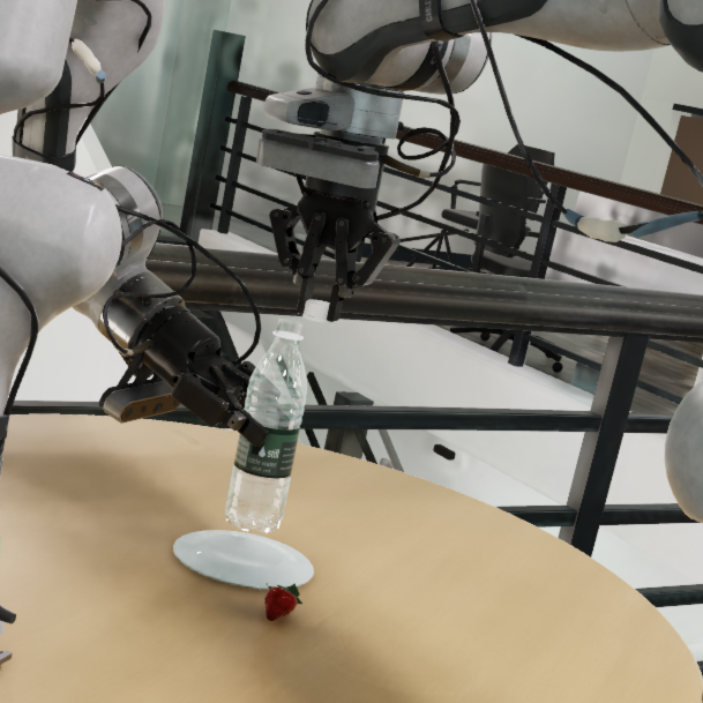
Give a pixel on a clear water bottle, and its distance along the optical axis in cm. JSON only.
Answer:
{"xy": [288, 388], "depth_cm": 141.8}

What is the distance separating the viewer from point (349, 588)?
1477 millimetres

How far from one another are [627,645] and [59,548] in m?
0.618

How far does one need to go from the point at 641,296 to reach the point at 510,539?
33.08 inches

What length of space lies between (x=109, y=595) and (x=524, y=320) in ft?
3.728

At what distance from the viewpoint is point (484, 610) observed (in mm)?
1498

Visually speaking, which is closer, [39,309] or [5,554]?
[39,309]

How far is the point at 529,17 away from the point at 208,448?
908mm

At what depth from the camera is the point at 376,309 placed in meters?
2.117

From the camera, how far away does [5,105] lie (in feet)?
3.576

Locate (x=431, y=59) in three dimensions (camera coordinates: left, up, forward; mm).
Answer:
(-70, 259, 1254)

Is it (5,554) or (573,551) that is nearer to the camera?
(5,554)

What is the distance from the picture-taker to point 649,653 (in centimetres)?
147.4

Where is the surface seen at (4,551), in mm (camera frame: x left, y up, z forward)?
(354, -203, 1378)

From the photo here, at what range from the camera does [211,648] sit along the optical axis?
1260 mm

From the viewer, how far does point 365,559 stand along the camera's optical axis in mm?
1574

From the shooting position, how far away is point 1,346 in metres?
1.078

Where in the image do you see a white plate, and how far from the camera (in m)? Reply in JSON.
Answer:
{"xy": [249, 560], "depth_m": 1.464}
